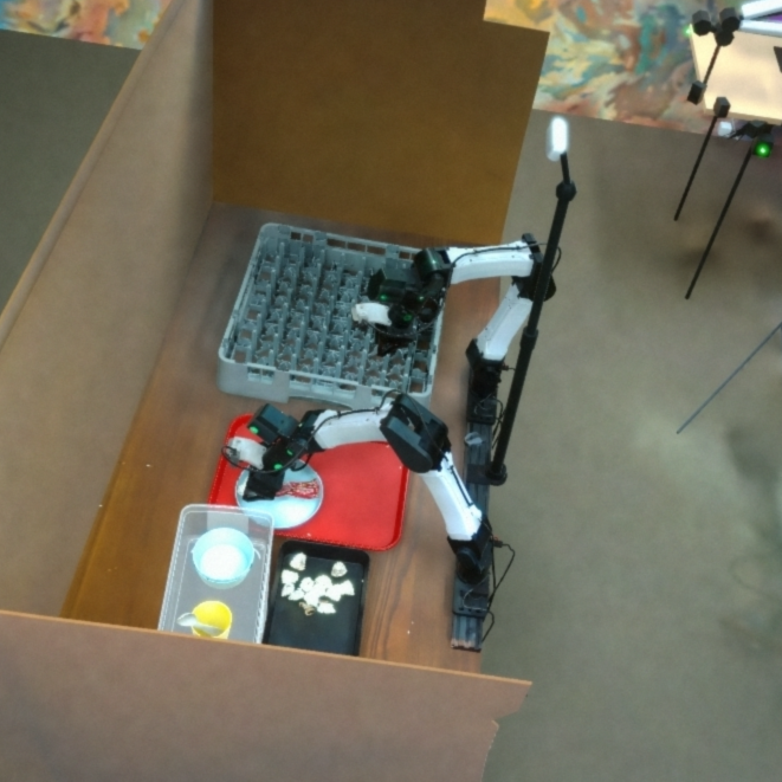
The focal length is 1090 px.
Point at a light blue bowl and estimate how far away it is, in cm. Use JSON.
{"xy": [225, 547], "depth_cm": 220.8}
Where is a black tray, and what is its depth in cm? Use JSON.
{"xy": [348, 634], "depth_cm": 212.7}
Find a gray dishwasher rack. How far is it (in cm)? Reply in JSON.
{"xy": [271, 241], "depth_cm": 281.5}
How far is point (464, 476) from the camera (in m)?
2.41
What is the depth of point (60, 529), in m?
2.00
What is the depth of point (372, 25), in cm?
255.5
